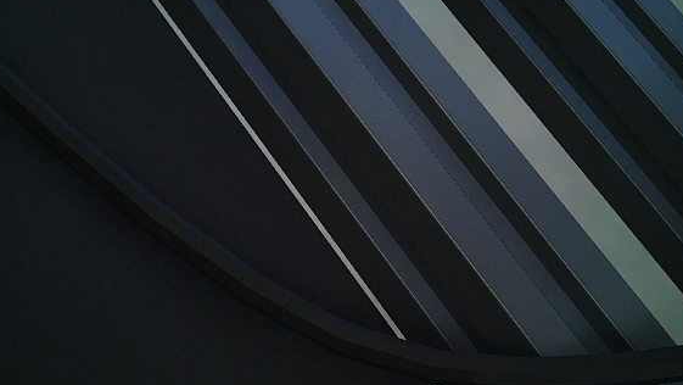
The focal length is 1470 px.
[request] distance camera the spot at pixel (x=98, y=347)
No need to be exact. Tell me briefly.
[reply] 10 inches.
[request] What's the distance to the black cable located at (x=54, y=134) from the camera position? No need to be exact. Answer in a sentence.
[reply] The depth is 11 inches.
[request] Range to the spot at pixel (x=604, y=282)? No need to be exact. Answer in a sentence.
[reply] It's roughly 11 inches from the lens.
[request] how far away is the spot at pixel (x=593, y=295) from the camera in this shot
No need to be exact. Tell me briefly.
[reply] Somewhere near 11 inches.
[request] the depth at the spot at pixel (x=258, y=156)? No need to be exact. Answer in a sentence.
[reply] Its depth is about 12 inches.
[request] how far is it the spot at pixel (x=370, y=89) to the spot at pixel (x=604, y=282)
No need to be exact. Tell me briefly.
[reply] Roughly 2 inches in a straight line.
